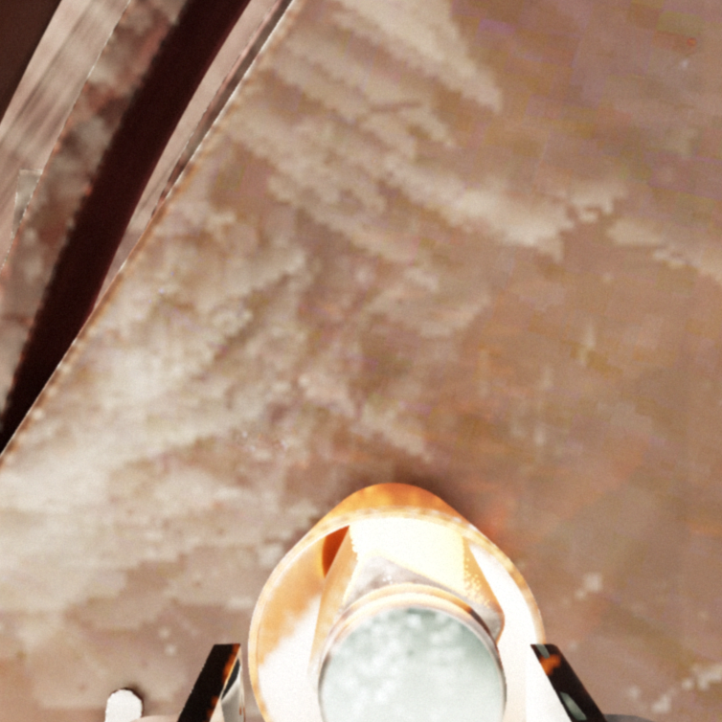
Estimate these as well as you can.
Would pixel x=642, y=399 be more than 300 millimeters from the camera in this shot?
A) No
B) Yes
A
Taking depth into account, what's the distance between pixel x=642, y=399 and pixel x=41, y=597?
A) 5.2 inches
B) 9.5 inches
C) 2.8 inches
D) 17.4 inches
B
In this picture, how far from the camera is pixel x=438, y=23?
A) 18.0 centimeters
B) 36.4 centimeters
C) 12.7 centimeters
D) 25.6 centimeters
D
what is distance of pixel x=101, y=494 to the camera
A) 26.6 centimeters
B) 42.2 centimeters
A
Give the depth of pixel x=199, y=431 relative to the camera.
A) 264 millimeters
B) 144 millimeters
A
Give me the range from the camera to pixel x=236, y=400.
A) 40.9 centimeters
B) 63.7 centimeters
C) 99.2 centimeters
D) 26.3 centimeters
D
